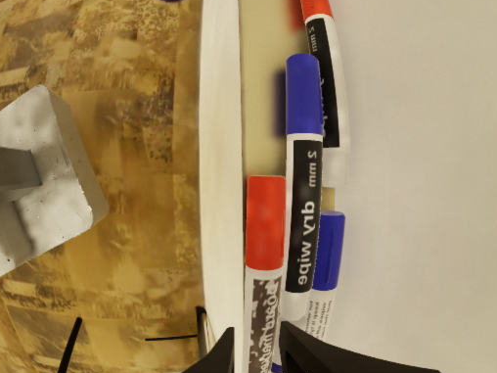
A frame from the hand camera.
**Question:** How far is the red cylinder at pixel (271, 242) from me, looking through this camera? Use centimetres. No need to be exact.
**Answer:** It's roughly 9 centimetres from the lens.

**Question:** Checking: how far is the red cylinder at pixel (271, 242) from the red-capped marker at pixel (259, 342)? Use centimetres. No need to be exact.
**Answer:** About 6 centimetres, straight-line.

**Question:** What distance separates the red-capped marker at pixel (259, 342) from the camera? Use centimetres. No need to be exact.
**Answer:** Depth: 10 centimetres.

